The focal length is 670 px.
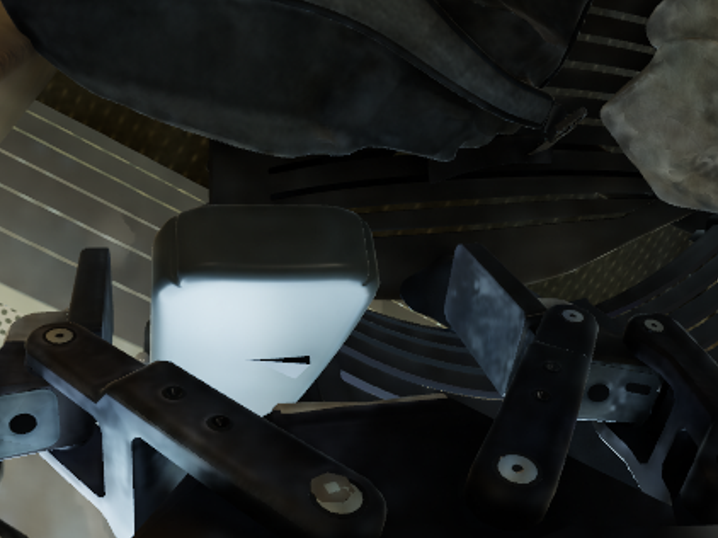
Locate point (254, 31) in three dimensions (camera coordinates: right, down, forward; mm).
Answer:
(-60, -146, 395)

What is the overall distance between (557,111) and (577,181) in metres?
0.12

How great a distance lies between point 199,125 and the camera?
16.06 inches

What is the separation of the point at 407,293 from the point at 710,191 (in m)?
0.27

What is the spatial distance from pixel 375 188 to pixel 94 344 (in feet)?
1.54

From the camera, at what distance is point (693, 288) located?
1.709 ft

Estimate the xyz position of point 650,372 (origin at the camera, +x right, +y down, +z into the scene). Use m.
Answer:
(0.062, 0.021, 0.134)

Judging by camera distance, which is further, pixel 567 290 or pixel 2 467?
pixel 567 290

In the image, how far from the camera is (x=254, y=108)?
0.41m

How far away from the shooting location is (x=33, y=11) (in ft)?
1.15

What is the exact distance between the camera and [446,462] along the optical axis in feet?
0.31

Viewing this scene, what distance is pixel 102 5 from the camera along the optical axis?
36.2cm

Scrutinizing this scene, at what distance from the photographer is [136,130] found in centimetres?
86.3

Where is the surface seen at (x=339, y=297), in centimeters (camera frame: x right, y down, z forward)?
(-0.4, 0.6, 15.0)

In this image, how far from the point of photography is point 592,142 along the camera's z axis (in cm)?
61.3

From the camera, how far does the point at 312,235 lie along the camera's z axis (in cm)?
14.3

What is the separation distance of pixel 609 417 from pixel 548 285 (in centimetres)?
115.0

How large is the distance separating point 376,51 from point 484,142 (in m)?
0.12

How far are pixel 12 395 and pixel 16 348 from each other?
0.01m
